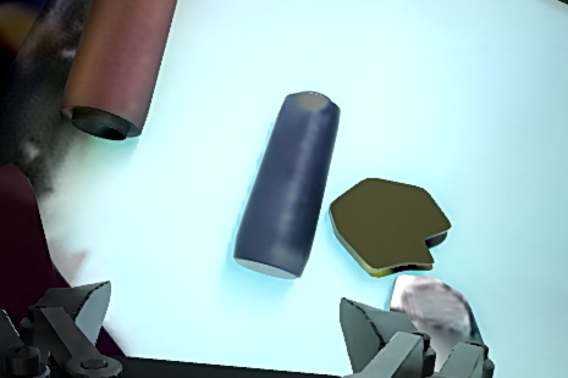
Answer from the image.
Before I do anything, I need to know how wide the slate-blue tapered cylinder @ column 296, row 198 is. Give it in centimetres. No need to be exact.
4

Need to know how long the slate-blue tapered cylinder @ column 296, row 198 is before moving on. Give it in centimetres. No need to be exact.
11

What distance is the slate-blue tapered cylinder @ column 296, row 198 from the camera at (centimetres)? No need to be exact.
39

